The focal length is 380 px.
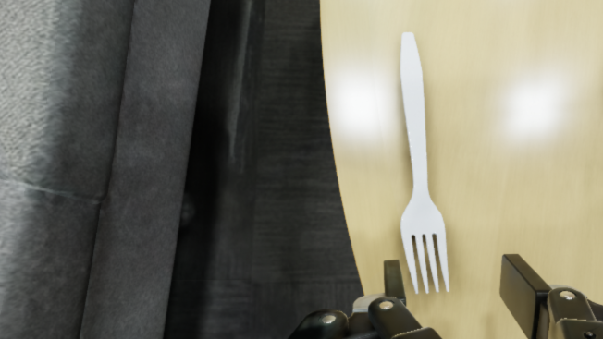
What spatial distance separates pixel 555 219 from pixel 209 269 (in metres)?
0.70

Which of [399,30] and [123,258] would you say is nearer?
[399,30]

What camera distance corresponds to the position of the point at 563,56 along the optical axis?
0.22 metres

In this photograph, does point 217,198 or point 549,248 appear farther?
point 217,198

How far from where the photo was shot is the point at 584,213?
18.8 cm

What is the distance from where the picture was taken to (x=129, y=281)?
0.54 m

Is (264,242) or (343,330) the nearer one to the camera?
(343,330)

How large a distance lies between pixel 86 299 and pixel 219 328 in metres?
0.33

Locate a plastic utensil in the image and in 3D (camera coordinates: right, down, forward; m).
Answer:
(424, 211), at (0.073, 0.024, 0.206)

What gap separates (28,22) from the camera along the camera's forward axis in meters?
0.45

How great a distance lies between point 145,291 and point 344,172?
17.84 inches

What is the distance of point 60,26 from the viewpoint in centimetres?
45.5

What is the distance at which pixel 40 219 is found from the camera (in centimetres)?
42.3

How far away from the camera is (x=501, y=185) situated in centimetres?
20.4

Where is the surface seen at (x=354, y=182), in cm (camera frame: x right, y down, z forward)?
(3.4, 0.9, 22.4)

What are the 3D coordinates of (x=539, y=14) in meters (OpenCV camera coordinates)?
(0.156, -0.101, 0.232)

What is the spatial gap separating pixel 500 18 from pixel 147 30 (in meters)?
0.48

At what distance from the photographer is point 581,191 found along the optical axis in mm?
192
